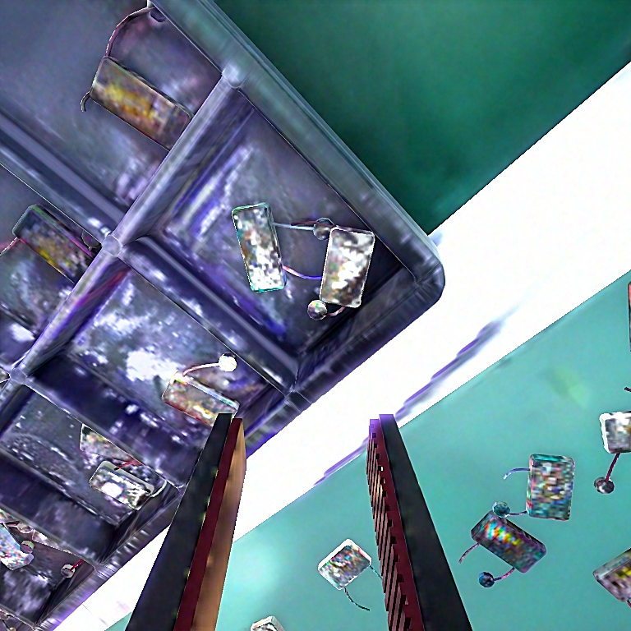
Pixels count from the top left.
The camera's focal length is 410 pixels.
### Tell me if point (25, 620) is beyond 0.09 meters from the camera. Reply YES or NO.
YES

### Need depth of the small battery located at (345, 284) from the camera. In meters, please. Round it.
0.15

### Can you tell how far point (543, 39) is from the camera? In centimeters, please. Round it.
15

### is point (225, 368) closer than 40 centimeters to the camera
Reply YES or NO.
YES

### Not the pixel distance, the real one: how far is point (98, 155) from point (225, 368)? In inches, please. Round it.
4

